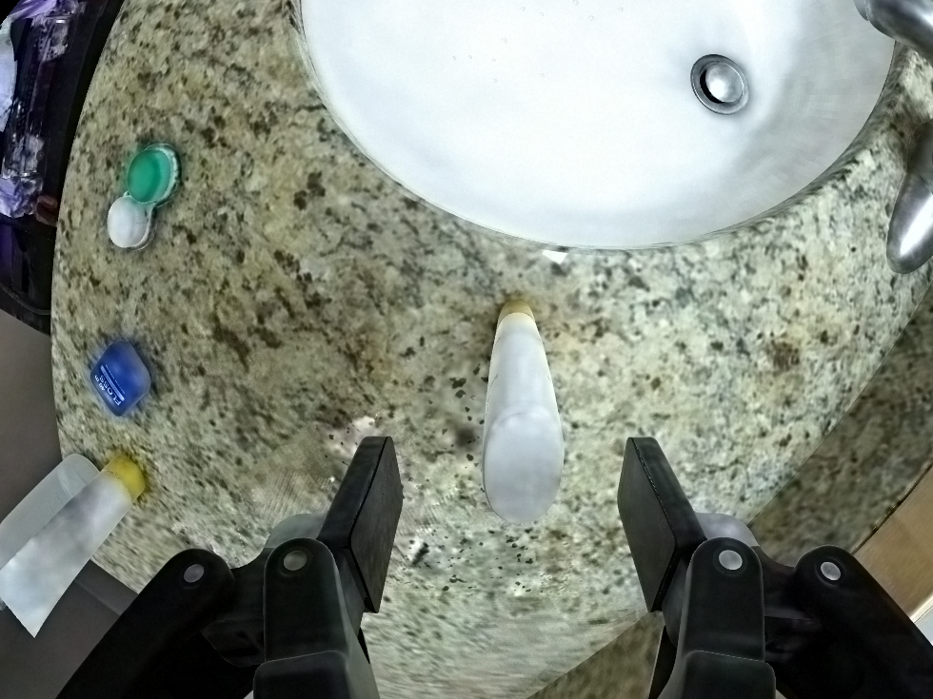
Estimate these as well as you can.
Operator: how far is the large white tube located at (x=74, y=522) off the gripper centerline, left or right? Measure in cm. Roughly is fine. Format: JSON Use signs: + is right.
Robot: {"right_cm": -30}
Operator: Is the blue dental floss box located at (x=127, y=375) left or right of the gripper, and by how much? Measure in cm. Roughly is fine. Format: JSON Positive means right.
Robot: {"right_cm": -24}
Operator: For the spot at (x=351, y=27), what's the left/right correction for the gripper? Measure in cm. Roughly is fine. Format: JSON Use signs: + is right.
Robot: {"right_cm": -9}
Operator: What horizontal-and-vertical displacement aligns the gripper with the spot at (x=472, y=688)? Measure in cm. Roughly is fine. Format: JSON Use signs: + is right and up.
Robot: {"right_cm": -4, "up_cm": -38}
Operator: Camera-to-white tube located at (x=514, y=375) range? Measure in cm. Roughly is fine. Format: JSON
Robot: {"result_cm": 12}
